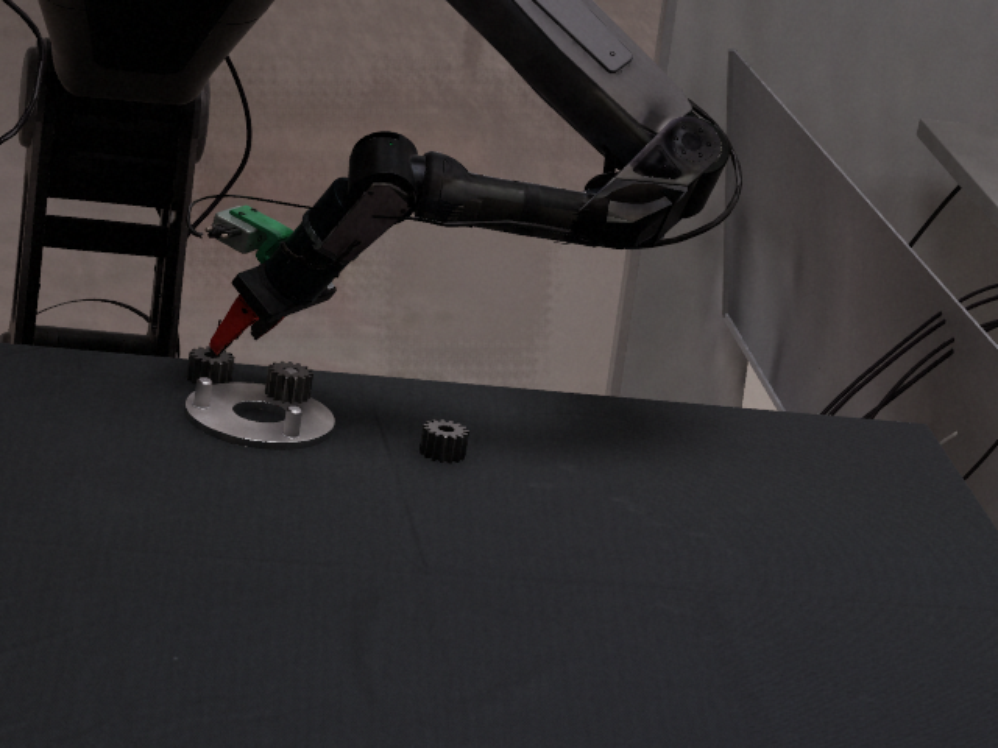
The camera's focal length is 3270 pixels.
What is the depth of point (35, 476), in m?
2.80
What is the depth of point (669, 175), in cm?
293.4
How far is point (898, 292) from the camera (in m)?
4.09
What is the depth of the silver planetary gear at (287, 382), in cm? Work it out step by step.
Physical size ≈ 4.2 cm
Edges: (266, 379), (311, 386)
Apparent size = √((311 − 266)² + (386 − 379)²) = 46 px
Distance from the camera = focal length × physical size ÷ apparent size = 3270 × 4.2 ÷ 46 = 298.6 cm
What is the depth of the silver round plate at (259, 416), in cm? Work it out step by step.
Physical size ≈ 13.6 cm
Edges: (185, 404), (333, 428)
Apparent size = √((333 − 185)² + (428 − 404)²) = 150 px
Distance from the camera = focal length × physical size ÷ apparent size = 3270 × 13.6 ÷ 150 = 296.5 cm
